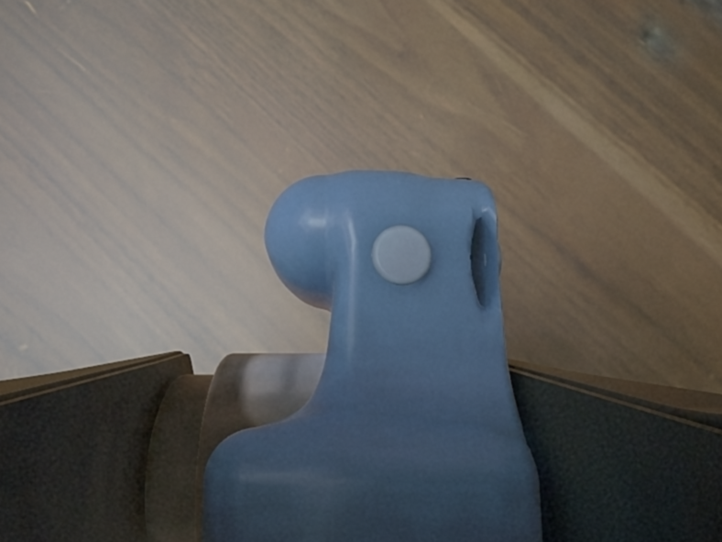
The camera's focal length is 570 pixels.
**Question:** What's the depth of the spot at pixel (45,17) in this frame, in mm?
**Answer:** 213 mm

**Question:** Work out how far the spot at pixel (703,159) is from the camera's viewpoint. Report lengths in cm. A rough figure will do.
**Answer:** 22 cm

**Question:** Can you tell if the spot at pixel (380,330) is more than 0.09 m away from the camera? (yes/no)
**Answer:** no

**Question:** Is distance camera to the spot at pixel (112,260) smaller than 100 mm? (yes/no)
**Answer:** no

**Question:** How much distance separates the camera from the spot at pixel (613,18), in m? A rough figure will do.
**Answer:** 0.23 m

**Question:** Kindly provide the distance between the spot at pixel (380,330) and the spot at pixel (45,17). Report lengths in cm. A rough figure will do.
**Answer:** 22 cm

